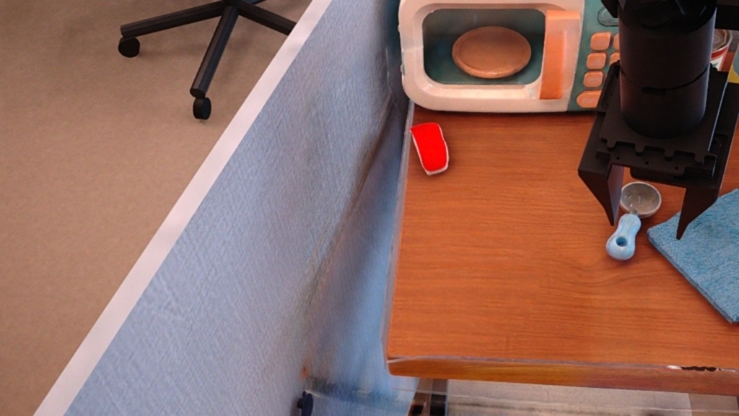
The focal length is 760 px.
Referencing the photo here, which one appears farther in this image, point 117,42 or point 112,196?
point 117,42

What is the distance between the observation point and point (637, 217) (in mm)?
666

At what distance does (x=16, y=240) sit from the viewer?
1.695 meters

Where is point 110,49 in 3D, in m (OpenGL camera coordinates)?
(-0.724, 0.443, -2.129)

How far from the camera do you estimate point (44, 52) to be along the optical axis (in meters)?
2.146

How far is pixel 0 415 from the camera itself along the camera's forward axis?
1.415 m

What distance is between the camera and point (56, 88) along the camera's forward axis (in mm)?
2035

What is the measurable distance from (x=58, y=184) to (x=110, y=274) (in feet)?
1.081

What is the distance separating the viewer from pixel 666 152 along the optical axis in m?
0.531

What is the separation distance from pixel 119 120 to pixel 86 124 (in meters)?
0.083

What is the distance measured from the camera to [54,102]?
6.556 feet

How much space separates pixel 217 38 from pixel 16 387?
0.950 meters

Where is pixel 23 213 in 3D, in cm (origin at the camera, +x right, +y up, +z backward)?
(-79.4, -1.2, -174.7)

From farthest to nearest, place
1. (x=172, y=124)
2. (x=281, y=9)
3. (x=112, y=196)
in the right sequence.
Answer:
(x=281, y=9) > (x=172, y=124) > (x=112, y=196)

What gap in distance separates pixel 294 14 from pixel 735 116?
1745 millimetres

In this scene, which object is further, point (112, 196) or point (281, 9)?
point (281, 9)

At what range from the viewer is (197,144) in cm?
184.9

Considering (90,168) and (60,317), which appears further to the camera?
(90,168)

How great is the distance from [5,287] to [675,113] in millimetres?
1487

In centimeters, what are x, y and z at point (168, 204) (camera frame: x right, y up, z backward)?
(-45.6, 0.7, -172.7)

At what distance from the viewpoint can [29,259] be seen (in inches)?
65.16

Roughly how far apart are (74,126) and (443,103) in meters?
1.410

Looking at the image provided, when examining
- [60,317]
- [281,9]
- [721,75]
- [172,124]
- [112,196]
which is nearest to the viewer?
[721,75]
